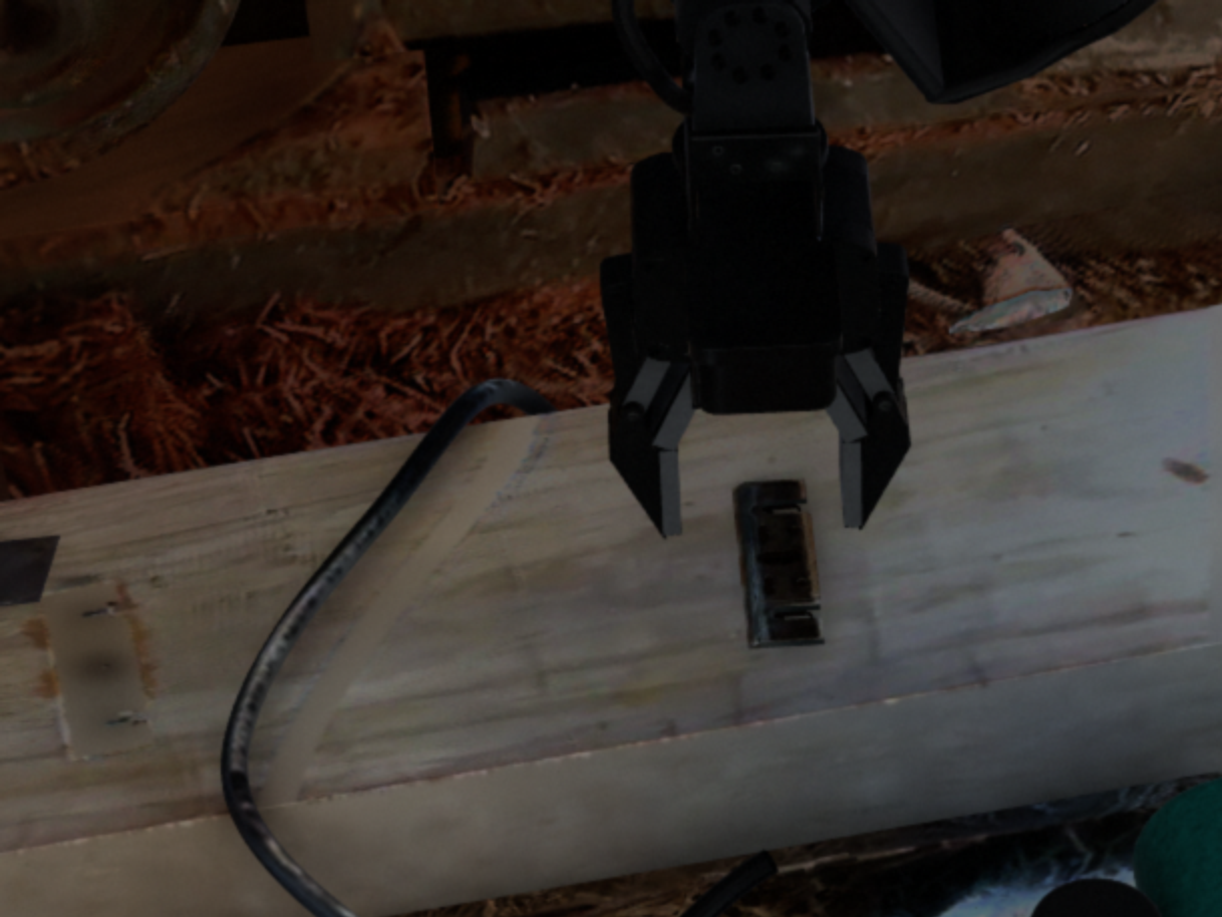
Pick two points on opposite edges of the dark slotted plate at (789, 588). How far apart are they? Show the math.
Physical span ≈ 2.7 cm
Edge pixels: (740, 567), (816, 559)
Span in the image = √((816 − 740)² + (567 − 559)²) = 76 px
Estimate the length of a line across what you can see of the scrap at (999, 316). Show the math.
Physical span ≈ 8.3 cm
Edge pixels: (951, 333), (1071, 291)
Span in the image = √((1071 − 951)² + (333 − 291)²) = 127 px
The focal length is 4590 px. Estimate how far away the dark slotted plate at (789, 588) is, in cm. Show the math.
Distance from the camera = focal length × physical span / span in the image = 4590 × 2.7 / 76 = 163.1 cm
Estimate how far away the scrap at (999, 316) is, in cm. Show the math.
Distance from the camera = focal length × physical span / span in the image = 4590 × 8.3 / 127 = 300.0 cm
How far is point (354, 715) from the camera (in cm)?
156.8
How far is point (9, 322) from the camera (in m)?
2.775
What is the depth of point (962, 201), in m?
2.831
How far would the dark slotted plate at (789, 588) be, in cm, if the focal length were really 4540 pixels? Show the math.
Distance from the camera = focal length × physical span / span in the image = 4540 × 2.7 / 76 = 161.3 cm
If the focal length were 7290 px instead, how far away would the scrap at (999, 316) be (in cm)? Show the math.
Distance from the camera = focal length × physical span / span in the image = 7290 × 8.3 / 127 = 476.4 cm
